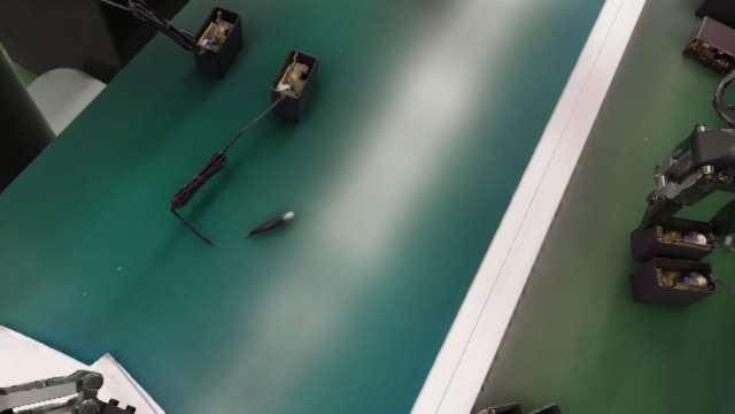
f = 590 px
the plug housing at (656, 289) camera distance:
46.7 centimetres
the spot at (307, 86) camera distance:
52.1 centimetres
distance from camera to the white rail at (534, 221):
50.5 centimetres
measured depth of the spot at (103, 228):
47.4 centimetres
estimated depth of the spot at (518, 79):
59.5 centimetres
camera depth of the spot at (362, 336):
46.0 centimetres
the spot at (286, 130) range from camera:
53.6 centimetres
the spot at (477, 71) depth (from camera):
59.3 centimetres
